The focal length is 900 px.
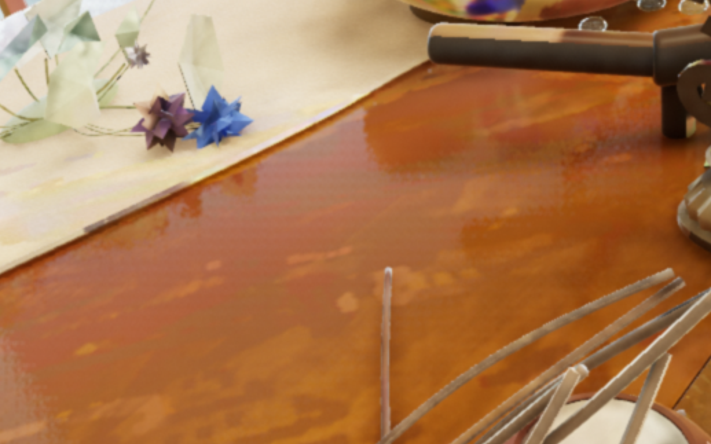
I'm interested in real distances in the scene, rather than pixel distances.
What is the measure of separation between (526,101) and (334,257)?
6.72 inches

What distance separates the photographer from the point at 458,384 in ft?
1.00

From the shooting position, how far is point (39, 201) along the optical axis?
54.8cm

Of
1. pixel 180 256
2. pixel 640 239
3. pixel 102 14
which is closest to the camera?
pixel 640 239

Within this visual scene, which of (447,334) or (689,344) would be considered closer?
(689,344)

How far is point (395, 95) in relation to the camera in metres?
0.58

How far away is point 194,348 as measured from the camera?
1.304 feet

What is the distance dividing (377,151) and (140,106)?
0.15 metres

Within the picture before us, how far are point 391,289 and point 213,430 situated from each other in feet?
0.34

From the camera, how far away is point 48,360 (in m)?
0.41

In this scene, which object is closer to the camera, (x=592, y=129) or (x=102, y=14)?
(x=592, y=129)

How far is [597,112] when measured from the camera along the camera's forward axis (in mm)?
504

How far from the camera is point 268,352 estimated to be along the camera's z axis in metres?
0.39

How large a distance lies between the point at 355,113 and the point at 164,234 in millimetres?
150

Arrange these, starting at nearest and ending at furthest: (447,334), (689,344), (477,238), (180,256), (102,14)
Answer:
(689,344) < (447,334) < (477,238) < (180,256) < (102,14)

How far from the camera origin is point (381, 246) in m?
0.43

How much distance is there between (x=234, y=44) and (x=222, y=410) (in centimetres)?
41.7

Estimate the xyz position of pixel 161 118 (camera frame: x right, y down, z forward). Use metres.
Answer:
(-0.122, -0.065, 0.564)

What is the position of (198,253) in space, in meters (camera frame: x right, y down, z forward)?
(-0.081, 0.016, 0.464)

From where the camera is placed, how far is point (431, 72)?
1.953 feet

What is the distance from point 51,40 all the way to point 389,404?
1.298ft

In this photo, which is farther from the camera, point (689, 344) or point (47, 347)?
point (47, 347)

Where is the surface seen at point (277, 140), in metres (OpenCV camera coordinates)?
(-0.048, -0.049, 0.548)
